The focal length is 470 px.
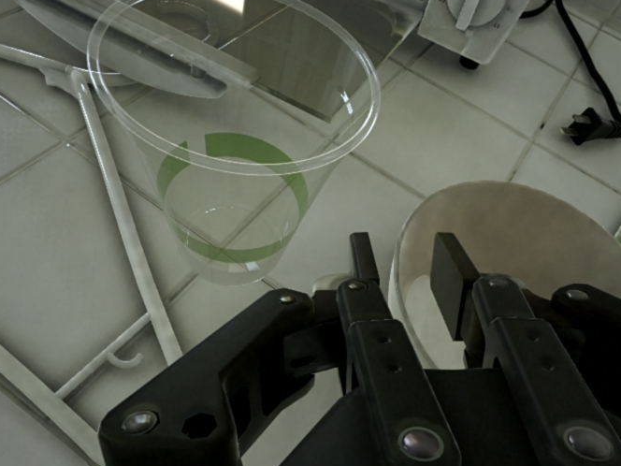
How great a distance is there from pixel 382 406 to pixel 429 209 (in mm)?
157

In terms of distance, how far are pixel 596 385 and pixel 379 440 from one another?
78mm

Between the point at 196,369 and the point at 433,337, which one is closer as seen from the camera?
the point at 196,369

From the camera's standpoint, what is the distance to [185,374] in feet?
0.295

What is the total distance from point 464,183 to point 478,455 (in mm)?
169

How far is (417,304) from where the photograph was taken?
0.240m

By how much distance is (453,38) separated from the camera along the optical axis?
358 mm

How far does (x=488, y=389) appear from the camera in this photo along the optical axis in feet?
0.287

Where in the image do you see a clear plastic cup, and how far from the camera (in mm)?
(209,82), 214 mm

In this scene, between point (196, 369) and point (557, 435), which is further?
point (196, 369)

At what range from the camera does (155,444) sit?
0.074 m

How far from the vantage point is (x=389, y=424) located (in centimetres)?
7.1

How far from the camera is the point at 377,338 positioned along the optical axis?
9.3 centimetres

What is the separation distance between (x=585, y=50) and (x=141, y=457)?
501 millimetres

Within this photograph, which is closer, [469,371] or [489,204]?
[469,371]

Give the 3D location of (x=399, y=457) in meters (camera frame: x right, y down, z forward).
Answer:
(0.013, 0.033, 0.065)

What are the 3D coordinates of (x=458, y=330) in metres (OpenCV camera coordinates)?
(0.044, 0.029, 0.135)

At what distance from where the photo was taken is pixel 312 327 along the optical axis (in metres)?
0.115
